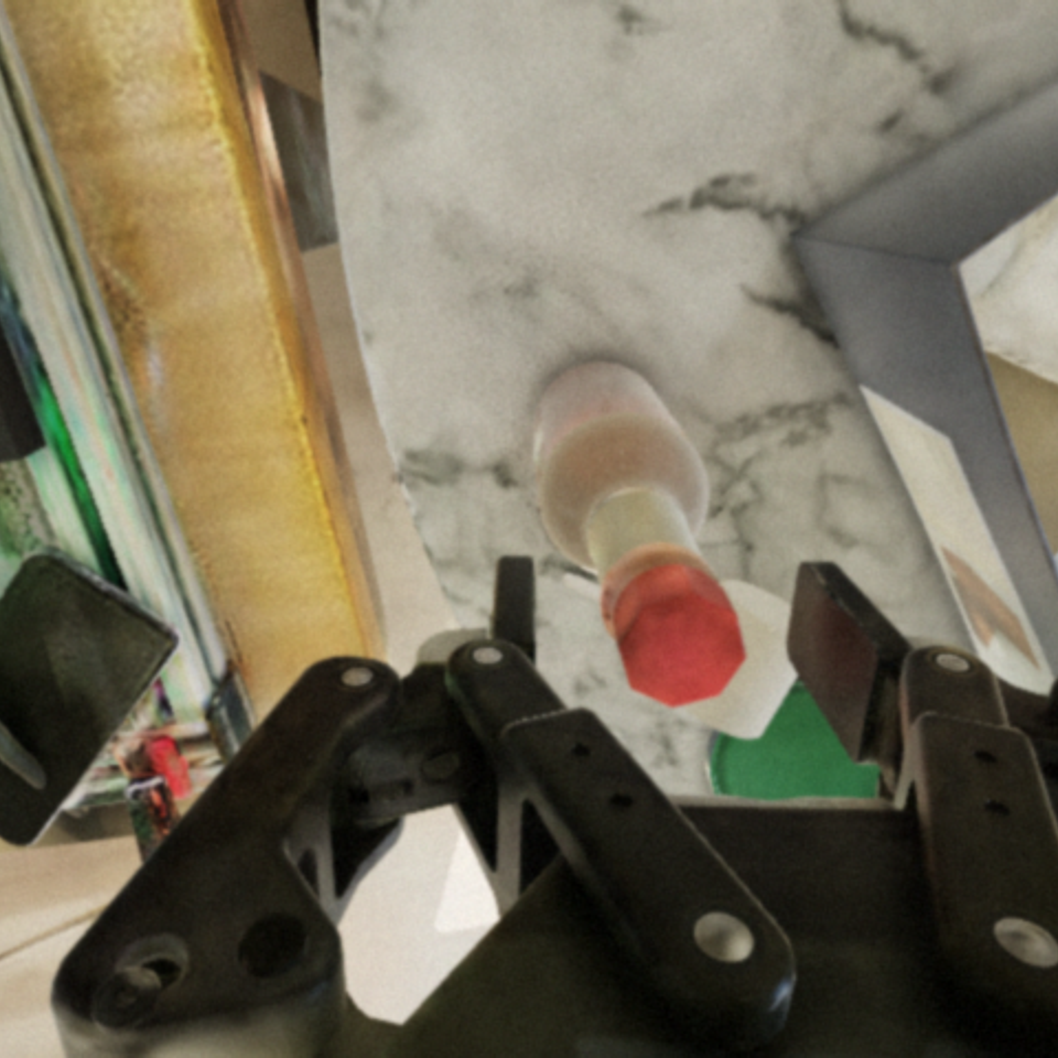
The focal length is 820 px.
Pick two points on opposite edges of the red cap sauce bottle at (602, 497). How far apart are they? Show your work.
Actual size ≈ 4.8 cm
Endpoints: (544, 530), (694, 447)
Size in pixels = √((694 - 544)² + (530 - 447)²) = 171 px
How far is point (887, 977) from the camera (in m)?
0.074
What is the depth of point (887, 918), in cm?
8.0
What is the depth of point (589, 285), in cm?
30.5
